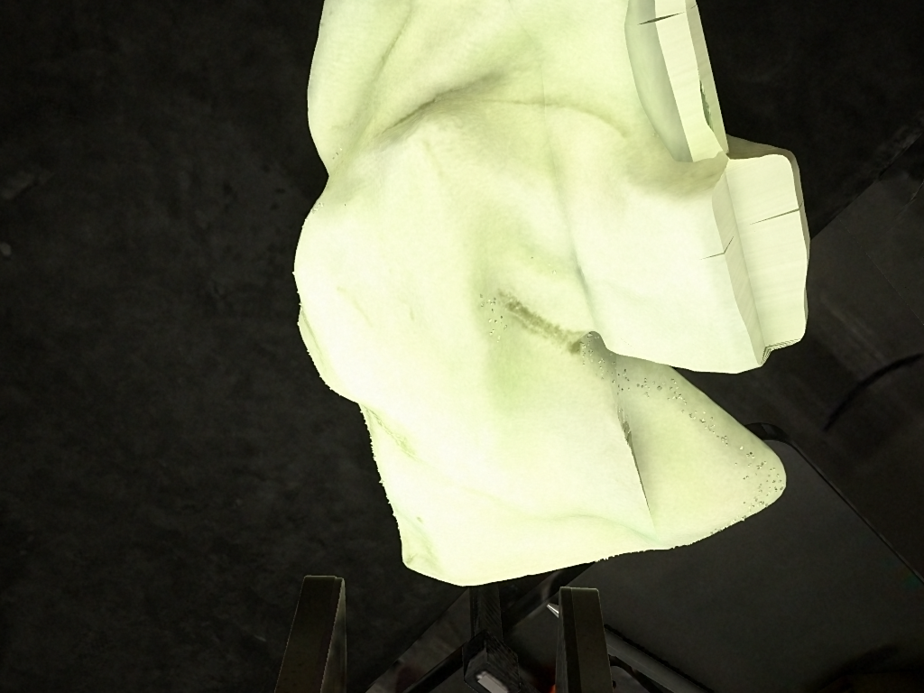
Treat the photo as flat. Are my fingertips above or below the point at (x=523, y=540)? Below
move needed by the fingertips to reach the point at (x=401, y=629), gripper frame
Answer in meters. Left by 0.026 meters, down by 0.170 meters, forward by 0.221 meters
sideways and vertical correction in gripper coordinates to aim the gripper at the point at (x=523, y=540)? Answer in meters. Right by 0.027 meters, down by 0.116 meters
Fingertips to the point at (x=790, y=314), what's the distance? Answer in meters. Approximately 0.201 meters
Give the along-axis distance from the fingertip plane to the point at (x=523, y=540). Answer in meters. Approximately 0.208 meters
